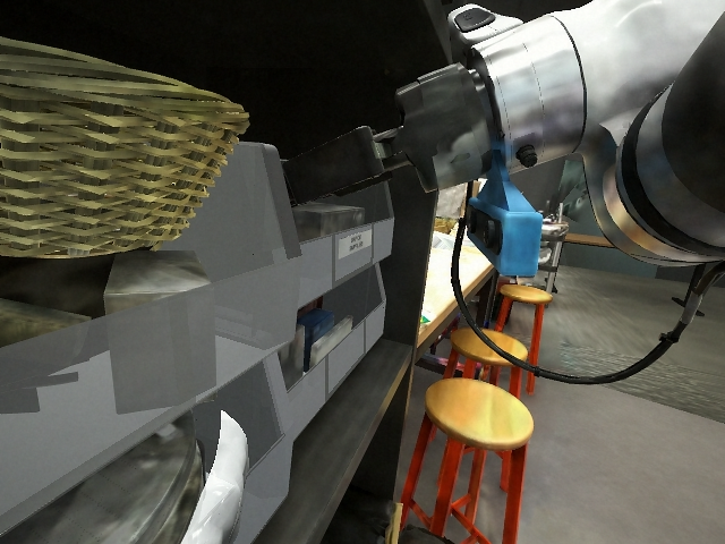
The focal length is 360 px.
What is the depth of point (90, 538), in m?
0.14
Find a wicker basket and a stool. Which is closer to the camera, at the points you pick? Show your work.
Wicker basket: at (153, 173), depth: about 12.3 cm
Stool: at (449, 400), depth: about 115.8 cm
Depths: 12.3 < 115.8
Closer to the camera: wicker basket
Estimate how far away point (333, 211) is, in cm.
39.0
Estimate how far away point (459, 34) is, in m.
0.25
